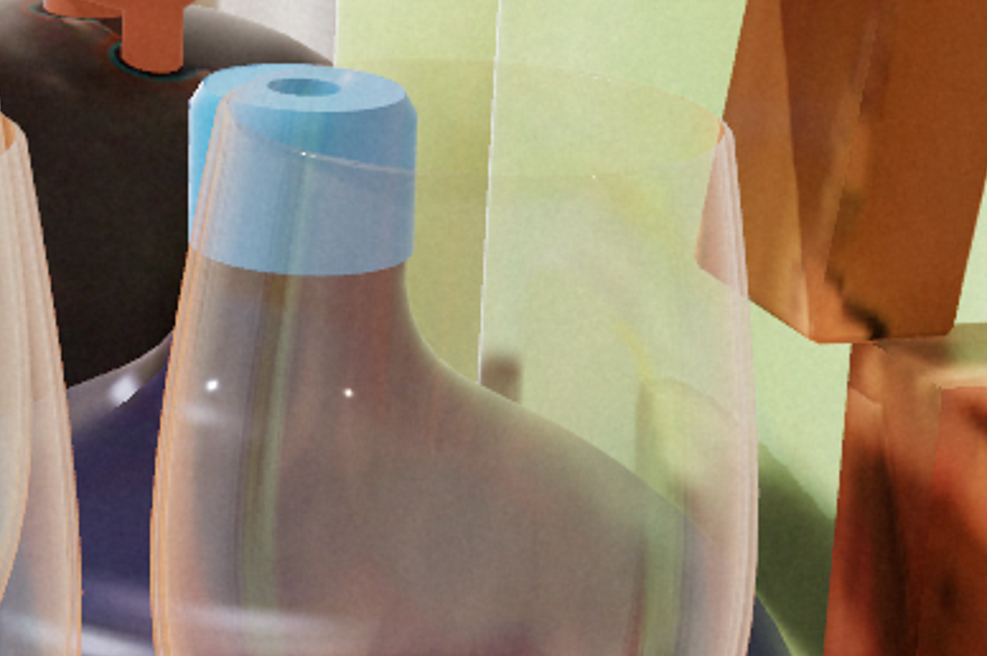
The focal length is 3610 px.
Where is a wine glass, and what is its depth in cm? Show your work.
Position in the image: (372, 334)
Opposite edges: (152, 612), (752, 612)
Apparent size = 752 − 152 = 600 px
True size ≈ 7.5 cm
Depth = focal length × true size / apparent size = 3610 × 7.5 / 600 = 45.1 cm
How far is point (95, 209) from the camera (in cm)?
123.2
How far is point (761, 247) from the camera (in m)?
0.783
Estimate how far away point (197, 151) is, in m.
0.846
